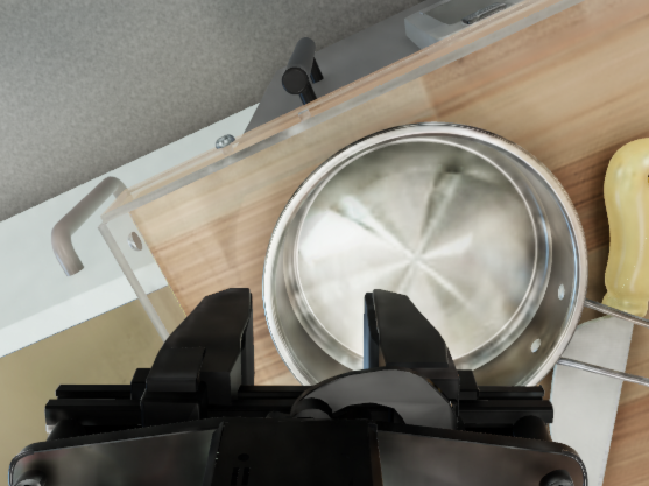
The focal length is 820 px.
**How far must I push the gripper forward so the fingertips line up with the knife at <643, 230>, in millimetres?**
50 millimetres

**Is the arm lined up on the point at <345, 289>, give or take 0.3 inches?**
no

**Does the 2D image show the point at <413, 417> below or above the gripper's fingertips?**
below

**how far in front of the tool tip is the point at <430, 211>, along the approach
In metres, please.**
0.07 metres

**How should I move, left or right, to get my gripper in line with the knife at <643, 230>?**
right

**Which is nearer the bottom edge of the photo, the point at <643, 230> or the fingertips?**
the fingertips

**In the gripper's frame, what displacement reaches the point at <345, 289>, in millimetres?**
right 12 millimetres, then down 17 millimetres, then forward 67 millimetres

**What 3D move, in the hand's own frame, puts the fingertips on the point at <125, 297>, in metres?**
left 0.08 metres, then down 0.05 metres, then forward 0.15 metres

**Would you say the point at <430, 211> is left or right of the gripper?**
right

